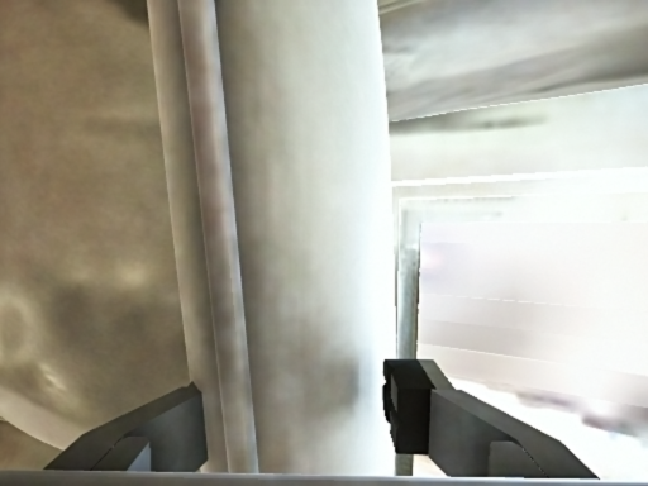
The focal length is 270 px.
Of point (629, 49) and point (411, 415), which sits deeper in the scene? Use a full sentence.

Seen from the camera, of point (629, 49) and point (411, 415) the further one is point (629, 49).

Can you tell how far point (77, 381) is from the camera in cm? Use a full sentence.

Measured from the camera, point (77, 381) is 21.9 centimeters away.

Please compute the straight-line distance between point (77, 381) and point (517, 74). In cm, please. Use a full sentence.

Point (77, 381) and point (517, 74) are 57.2 centimeters apart.

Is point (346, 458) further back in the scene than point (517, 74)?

No.

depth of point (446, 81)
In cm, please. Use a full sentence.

From the lens, point (446, 81) is about 38.7 centimeters away.

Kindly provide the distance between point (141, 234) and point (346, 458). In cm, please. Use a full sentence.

The estimated distance from point (346, 458) to point (141, 234) is 19.7 centimeters.

